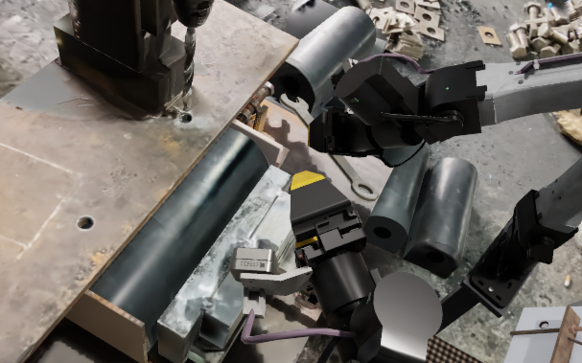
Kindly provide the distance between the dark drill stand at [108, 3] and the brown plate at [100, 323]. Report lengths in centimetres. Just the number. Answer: 36.8
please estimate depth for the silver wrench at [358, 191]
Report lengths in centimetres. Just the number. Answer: 70.5
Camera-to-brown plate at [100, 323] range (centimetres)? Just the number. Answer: 59.5
